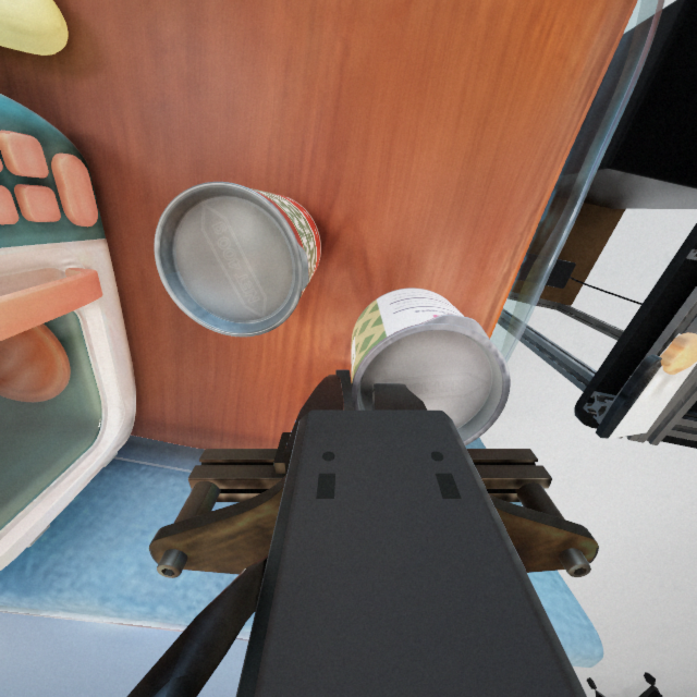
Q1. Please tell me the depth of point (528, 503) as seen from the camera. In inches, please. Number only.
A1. 3.1

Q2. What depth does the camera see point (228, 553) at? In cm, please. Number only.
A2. 6.7

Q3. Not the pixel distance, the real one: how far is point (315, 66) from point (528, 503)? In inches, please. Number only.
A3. 8.7

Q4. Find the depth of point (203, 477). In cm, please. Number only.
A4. 8.1

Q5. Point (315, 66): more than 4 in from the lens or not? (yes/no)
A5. Yes

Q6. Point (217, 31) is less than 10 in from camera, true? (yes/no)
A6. Yes

